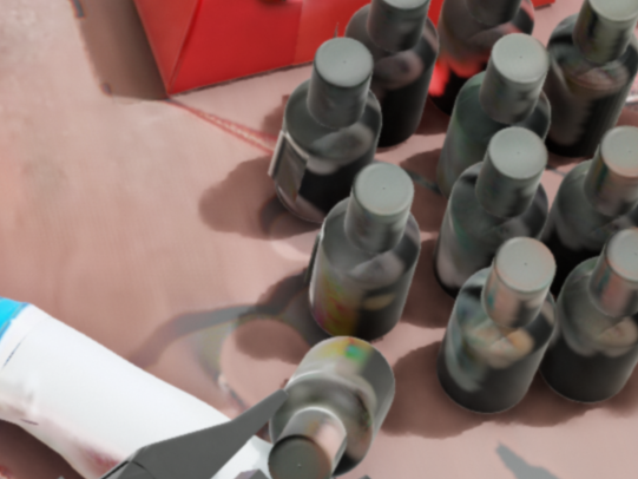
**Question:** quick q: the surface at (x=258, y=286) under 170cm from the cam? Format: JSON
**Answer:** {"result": true}

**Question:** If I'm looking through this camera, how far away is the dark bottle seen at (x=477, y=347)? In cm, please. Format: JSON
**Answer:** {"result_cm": 71.2}

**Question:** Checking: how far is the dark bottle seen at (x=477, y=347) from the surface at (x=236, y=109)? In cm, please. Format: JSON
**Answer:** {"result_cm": 15.5}

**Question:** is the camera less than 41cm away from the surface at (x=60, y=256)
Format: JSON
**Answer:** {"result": false}

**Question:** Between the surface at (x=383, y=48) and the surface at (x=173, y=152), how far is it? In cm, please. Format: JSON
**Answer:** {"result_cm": 9.6}

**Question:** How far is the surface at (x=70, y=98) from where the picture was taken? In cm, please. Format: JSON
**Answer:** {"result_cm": 80.1}

